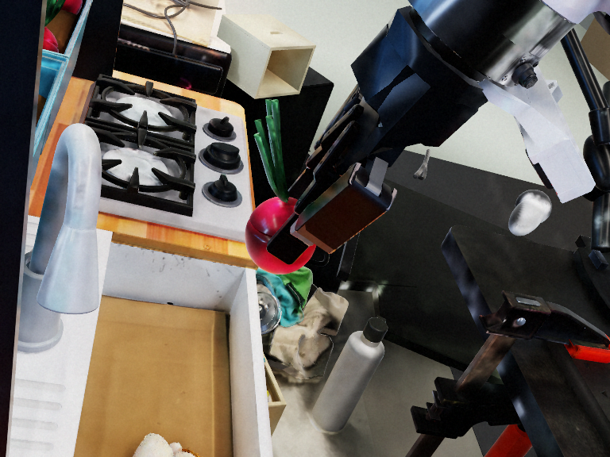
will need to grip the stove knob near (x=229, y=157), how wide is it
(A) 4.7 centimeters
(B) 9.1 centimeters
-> (A) 4.7 centimeters
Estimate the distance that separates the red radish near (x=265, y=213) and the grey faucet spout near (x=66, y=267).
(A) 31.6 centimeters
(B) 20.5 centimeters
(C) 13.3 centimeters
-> (C) 13.3 centimeters
